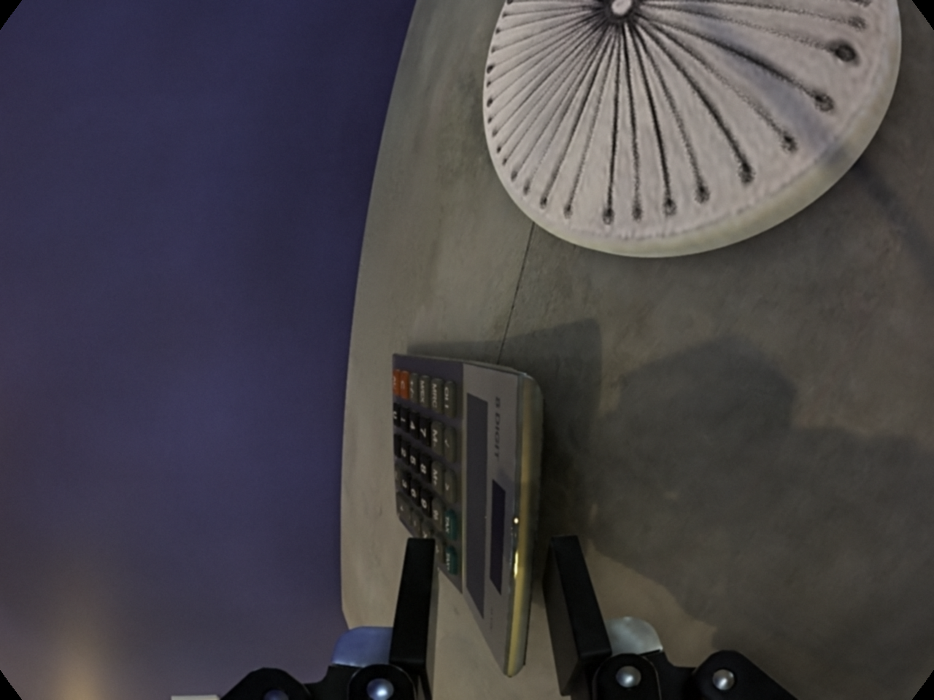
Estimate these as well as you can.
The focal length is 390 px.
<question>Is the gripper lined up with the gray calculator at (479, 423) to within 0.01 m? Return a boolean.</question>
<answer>False</answer>
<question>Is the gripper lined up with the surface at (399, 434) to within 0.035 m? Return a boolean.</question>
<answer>False</answer>
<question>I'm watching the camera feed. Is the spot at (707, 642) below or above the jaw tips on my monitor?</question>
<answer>Below</answer>
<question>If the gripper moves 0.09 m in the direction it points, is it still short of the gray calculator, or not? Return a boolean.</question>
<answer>False</answer>
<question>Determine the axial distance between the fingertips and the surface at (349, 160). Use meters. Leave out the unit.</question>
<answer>0.267</answer>
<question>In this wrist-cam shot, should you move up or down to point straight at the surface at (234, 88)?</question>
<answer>up</answer>
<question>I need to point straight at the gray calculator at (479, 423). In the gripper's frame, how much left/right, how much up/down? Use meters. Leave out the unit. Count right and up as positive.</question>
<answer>(-0.003, 0.023)</answer>
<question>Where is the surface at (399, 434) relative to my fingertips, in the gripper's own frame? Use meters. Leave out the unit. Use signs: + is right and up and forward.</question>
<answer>(-0.043, -0.025, 0.111)</answer>
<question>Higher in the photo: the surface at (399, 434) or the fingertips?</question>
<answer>The surface at (399, 434)</answer>
